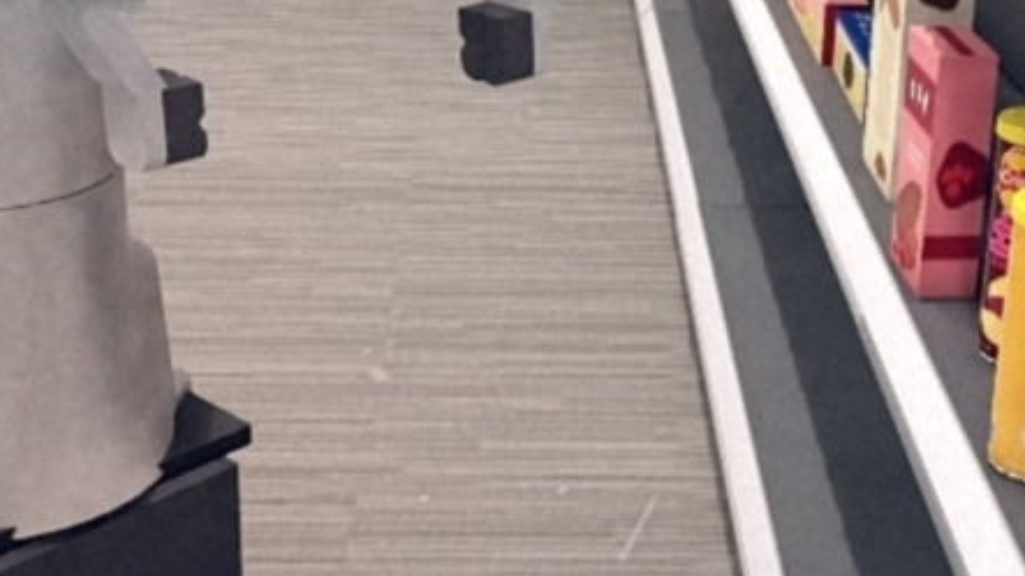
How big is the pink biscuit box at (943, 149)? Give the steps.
Physical size: about 25.0 cm
Edge pixels: (931, 295), (955, 25)
Size in the image = sqrt((955 - 931)^2 + (295 - 25)^2) = 271 px
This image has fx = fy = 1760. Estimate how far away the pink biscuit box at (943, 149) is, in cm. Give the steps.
Depth = focal length * physical size / size in the image = 1760 * 25.0 / 271 = 162.4 cm
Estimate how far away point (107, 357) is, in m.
0.749
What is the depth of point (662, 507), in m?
2.277
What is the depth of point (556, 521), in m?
2.236
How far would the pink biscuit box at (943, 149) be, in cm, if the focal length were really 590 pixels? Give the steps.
Depth = focal length * physical size / size in the image = 590 * 25.0 / 271 = 54.4 cm
